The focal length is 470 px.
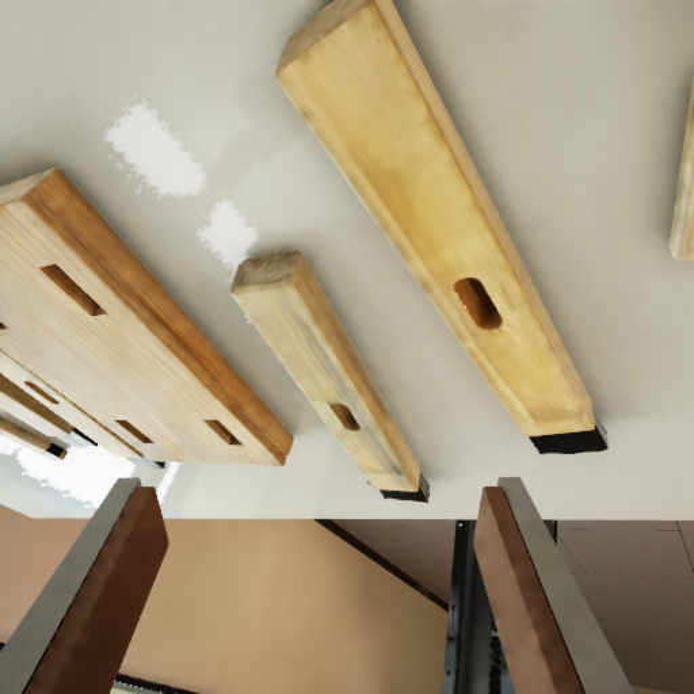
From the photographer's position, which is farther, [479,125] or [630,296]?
[630,296]

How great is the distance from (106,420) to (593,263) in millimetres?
337

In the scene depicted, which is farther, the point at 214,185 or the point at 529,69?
the point at 214,185

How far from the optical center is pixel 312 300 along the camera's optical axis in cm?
21.5

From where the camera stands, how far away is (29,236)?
207mm

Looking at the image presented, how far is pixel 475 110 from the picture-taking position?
0.492 ft

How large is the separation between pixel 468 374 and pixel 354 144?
0.148 metres

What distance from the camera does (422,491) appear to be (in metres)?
0.348

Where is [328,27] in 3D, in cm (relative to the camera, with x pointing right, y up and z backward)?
(-0.5, 8.6, -12.7)

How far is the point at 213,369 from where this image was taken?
11.14 inches

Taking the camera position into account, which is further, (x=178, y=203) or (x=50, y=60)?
(x=178, y=203)

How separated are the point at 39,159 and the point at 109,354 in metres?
0.110

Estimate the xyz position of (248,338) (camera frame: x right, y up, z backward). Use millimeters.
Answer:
(-57, 5, -275)

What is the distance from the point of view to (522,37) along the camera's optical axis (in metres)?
0.132

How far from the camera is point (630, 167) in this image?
0.153 meters

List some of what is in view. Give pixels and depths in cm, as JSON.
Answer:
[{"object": "wooden stool leg", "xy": [349, 73], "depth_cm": 13.1}, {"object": "wooden slotted seat board", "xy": [189, 408], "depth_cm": 30.7}]

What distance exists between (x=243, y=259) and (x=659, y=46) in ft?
0.561

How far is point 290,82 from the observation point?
137mm
